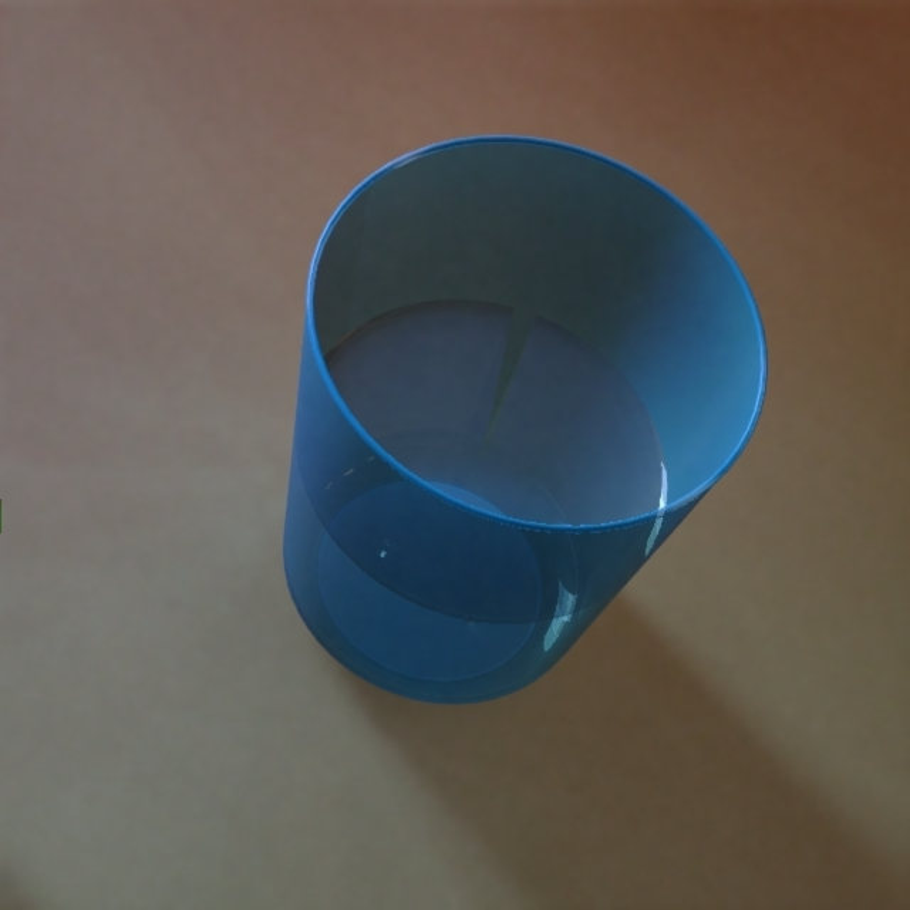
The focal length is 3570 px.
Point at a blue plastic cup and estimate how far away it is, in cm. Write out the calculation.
Position in the image: (613, 357)
Endpoints: (502, 696), (555, 140)
Apparent size = √((555 − 502)² + (696 − 140)²) = 559 px
Physical size ≈ 9.8 cm
Depth = focal length × physical size ÷ apparent size = 3570 × 9.8 ÷ 559 = 62.6 cm
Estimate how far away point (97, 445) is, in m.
0.65
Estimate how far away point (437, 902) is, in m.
0.62
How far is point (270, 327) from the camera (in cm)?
67.3
